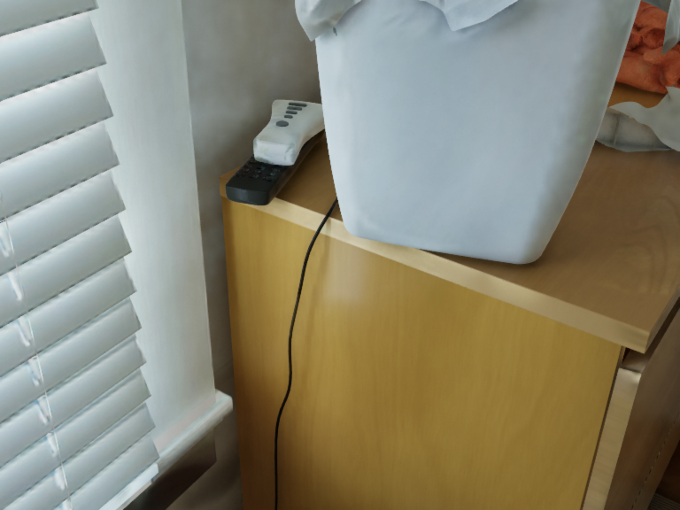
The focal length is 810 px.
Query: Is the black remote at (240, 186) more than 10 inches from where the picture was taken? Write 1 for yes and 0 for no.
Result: 1
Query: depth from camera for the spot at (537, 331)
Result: 28.4 inches.
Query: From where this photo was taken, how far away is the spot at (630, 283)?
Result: 28.1 inches.
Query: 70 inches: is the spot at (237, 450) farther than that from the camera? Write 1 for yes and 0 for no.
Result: 0
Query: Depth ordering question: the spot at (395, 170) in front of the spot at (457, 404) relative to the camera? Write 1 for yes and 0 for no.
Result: 1
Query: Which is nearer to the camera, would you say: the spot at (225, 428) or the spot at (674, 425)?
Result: The spot at (225, 428).
